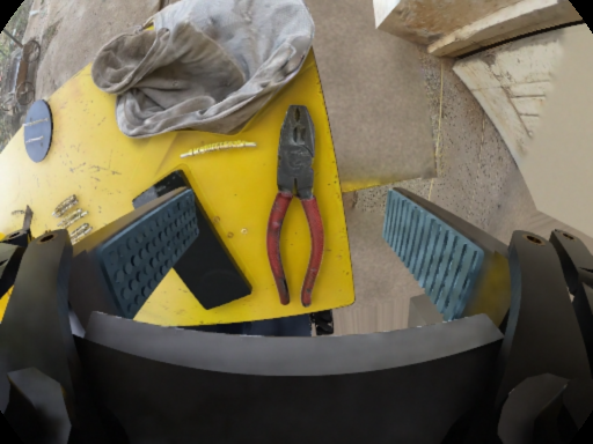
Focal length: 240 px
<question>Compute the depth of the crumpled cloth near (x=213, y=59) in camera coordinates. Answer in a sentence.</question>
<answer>Seen from the camera, the crumpled cloth near (x=213, y=59) lies at a depth of 159 millimeters.</answer>
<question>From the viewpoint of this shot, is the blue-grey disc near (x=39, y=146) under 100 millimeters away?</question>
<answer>no</answer>
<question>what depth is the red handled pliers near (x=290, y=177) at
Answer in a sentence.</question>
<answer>The estimated depth of the red handled pliers near (x=290, y=177) from the camera is 202 millimeters.</answer>
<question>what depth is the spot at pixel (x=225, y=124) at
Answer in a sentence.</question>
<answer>From the viewpoint of this photo, the spot at pixel (x=225, y=124) is 191 millimeters away.</answer>
